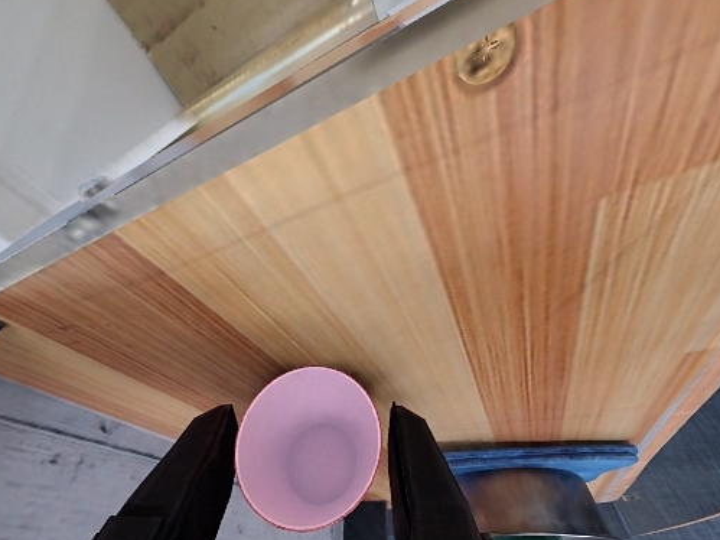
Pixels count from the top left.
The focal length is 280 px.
Measured from the camera, the cup near (326, 415) is 12 centimetres away.
Measured from the camera, the blue cloth near (589, 465) is 14 centimetres away.
Measured from the camera, the silver metal pan near (564, 493) is 14 centimetres away.
Measured from the camera, the spot at (385, 223) is 6 centimetres away.
Measured from the camera, the spot at (449, 475) is 8 centimetres away.
Measured from the camera, the spot at (531, 241) is 6 centimetres away.
